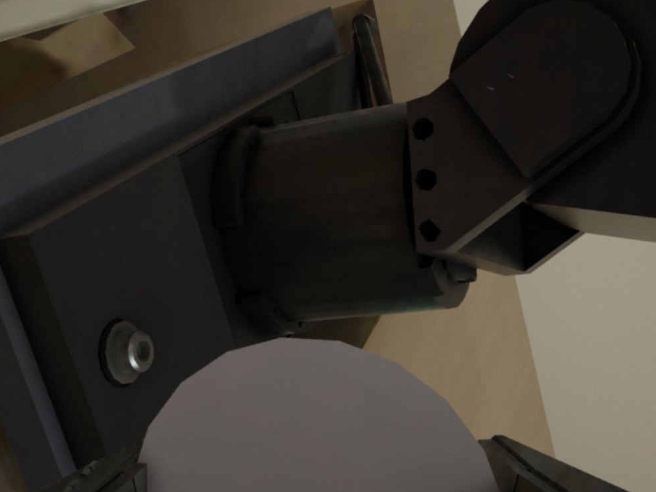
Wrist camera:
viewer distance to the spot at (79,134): 9.5 inches
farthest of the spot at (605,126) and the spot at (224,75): the spot at (224,75)
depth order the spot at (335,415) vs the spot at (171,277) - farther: the spot at (171,277)
